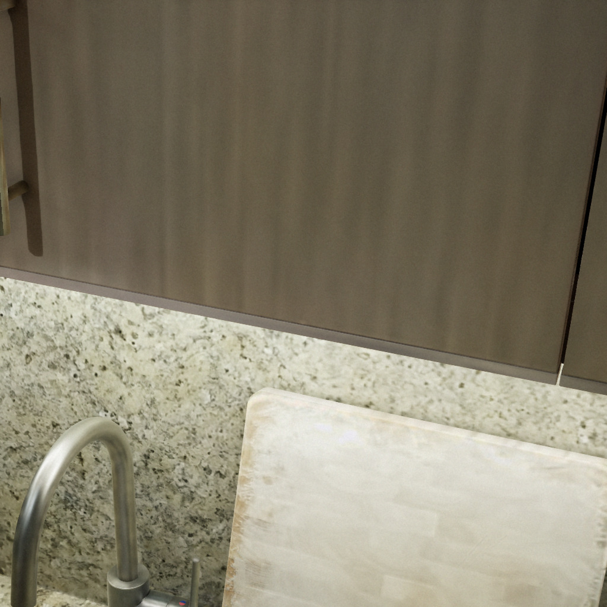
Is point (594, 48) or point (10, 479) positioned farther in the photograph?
point (10, 479)

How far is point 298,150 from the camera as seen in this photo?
694mm

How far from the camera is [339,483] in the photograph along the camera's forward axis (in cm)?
109.8

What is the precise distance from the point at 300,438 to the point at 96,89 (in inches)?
19.28

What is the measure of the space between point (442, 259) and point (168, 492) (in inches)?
25.48

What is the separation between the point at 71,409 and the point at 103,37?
2.040 ft

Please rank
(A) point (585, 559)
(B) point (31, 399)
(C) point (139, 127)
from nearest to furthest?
1. (C) point (139, 127)
2. (A) point (585, 559)
3. (B) point (31, 399)

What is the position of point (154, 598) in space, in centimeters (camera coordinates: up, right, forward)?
(-33.8, -17.0, 124.1)

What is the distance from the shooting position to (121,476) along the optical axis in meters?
1.168

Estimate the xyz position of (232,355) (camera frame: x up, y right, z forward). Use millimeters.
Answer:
(-54, -75, 1133)

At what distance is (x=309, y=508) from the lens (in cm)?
111.3

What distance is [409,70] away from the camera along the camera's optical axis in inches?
25.54

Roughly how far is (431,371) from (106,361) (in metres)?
0.365

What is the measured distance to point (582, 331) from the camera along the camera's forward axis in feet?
2.226

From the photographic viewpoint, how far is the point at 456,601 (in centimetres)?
108.2

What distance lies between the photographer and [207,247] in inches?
29.35

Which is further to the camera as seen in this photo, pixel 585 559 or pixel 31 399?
pixel 31 399
